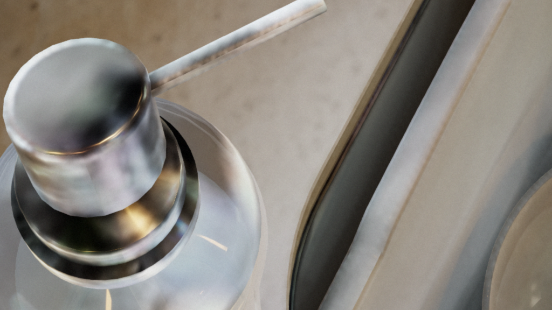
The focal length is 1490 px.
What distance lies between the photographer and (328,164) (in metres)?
0.48

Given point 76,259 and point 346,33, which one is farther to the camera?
point 346,33

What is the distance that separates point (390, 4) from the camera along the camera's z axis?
1.639 feet

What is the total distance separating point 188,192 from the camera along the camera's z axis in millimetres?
320

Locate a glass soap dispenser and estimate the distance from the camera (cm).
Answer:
[90, 249], 30.5 cm

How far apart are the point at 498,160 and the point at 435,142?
141 mm

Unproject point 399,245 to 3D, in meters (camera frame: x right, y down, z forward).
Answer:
(0.043, 0.032, 0.524)

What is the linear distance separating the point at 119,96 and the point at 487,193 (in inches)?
15.17

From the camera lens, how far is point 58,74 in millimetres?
282

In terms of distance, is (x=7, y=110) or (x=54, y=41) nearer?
(x=7, y=110)

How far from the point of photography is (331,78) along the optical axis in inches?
19.29

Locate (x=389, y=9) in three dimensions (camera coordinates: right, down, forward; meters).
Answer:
(0.038, -0.049, 0.499)

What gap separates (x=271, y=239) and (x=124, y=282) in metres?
0.15

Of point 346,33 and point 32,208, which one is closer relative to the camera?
point 32,208

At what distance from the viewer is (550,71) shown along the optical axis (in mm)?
665

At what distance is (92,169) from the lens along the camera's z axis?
0.28 metres

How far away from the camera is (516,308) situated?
0.66 metres
